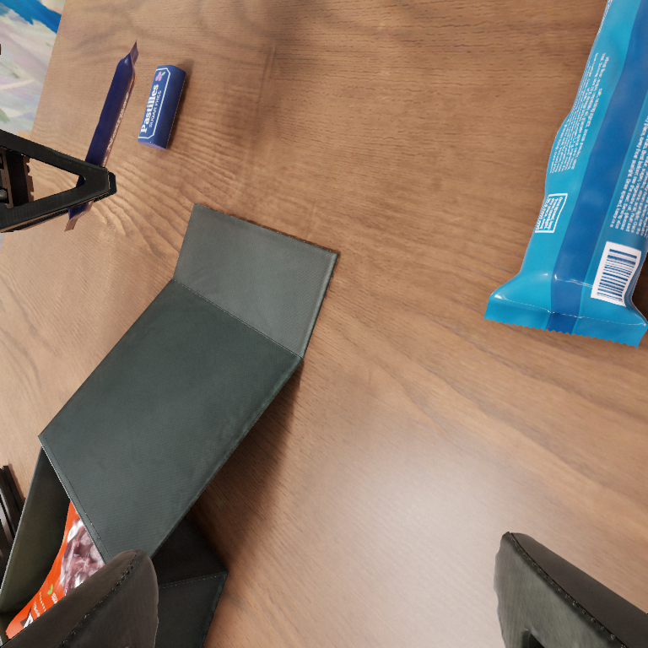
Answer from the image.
Query: Where along the depth axis is the small blue candy pack at column 164, row 105, counting from the camera? Answer in a sentence.
Result: The estimated depth of the small blue candy pack at column 164, row 105 from the camera is 521 mm.
Query: Camera-to-spot at column 542, row 132 range? Answer in a sentence.
Result: The z-distance from the camera to the spot at column 542, row 132 is 255 mm.
Query: Please estimate how far the small blue candy pack at column 164, row 105 lies from the spot at column 548, row 459. Answer in a sentence.
Result: Measured in 3D, the distance from the small blue candy pack at column 164, row 105 to the spot at column 548, row 459 is 478 mm.
Query: camera to the spot at column 548, row 459 longer than camera to the spot at column 625, row 611? Yes or no?
Result: yes
Query: What distance separates the spot at column 625, row 611 from the spot at column 123, row 524? Answer in a sentence.
Result: distance from the spot at column 625, row 611 to the spot at column 123, row 524 is roughly 346 mm
